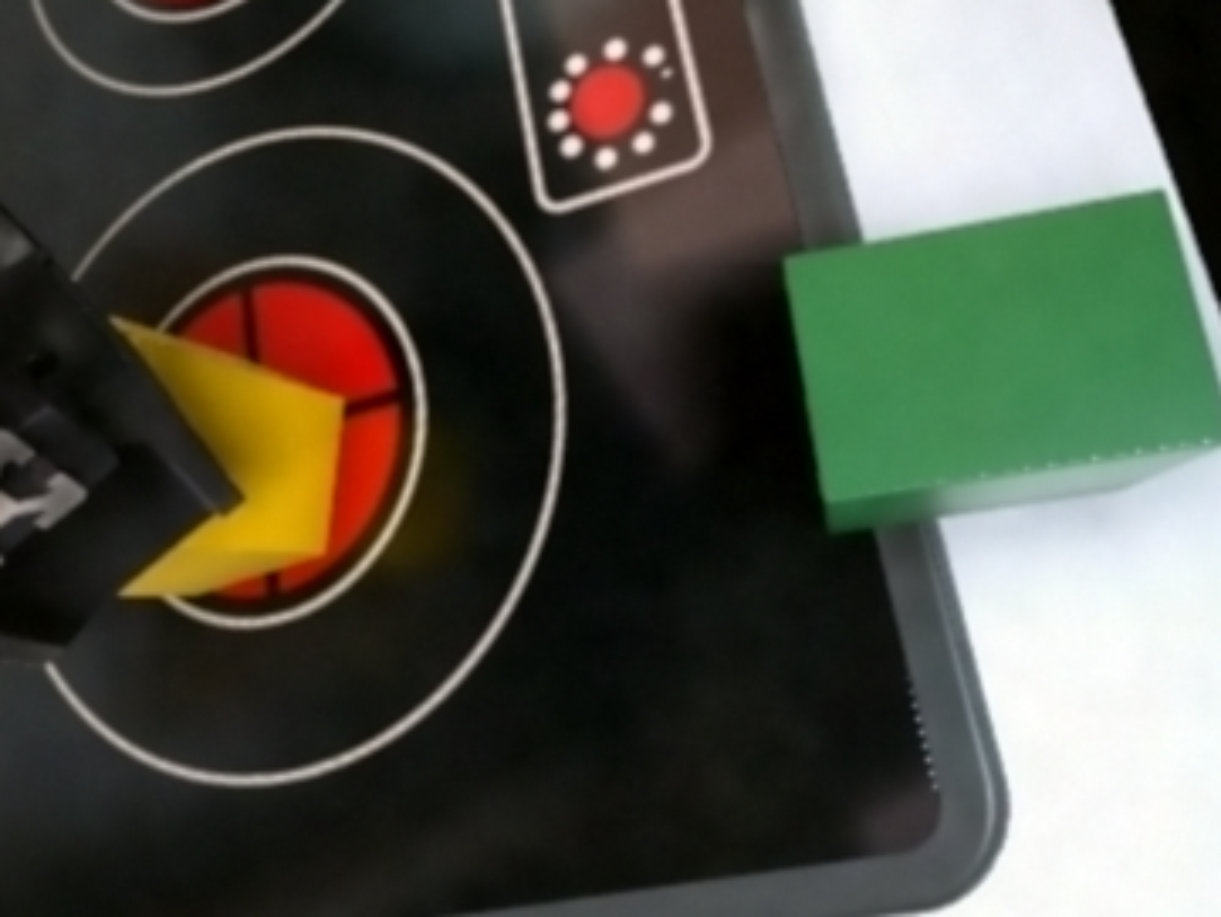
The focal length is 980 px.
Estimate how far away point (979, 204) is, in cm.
13.8
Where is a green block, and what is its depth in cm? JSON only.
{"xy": [962, 336], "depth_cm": 9.5}
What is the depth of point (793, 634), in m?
0.129
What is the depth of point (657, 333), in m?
0.143
